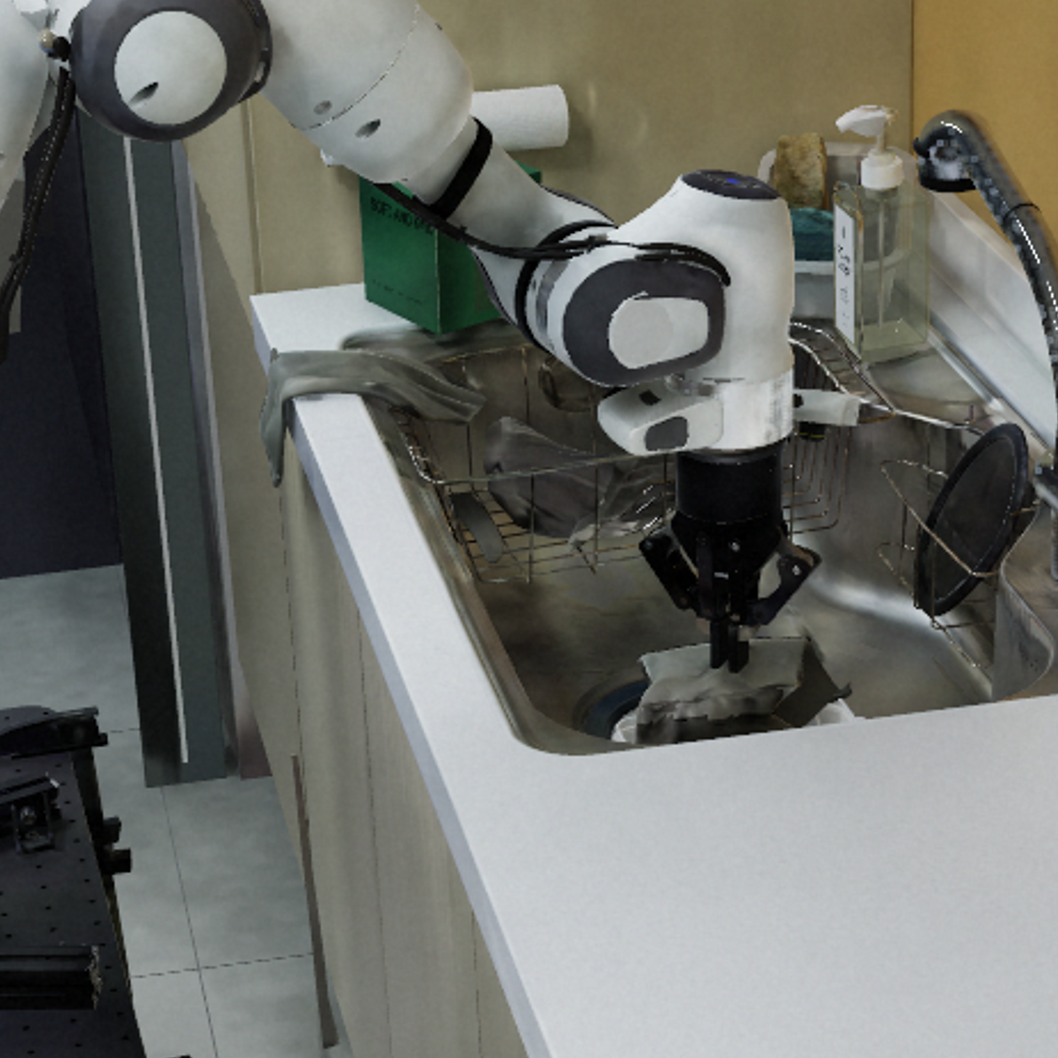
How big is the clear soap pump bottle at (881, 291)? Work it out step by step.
Real size ≈ 14.6 cm
Opposite edges: (881, 190), (881, 361)
Size in pixels = 361 - 190 = 171 px
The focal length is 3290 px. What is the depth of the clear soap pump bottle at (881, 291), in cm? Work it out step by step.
Depth = focal length · real size / size in pixels = 3290 · 14.6 / 171 = 280.9 cm
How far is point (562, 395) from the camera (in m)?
2.896
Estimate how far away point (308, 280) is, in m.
2.990
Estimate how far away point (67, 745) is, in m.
2.439
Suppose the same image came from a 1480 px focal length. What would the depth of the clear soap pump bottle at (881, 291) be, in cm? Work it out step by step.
Depth = focal length · real size / size in pixels = 1480 · 14.6 / 171 = 126.4 cm
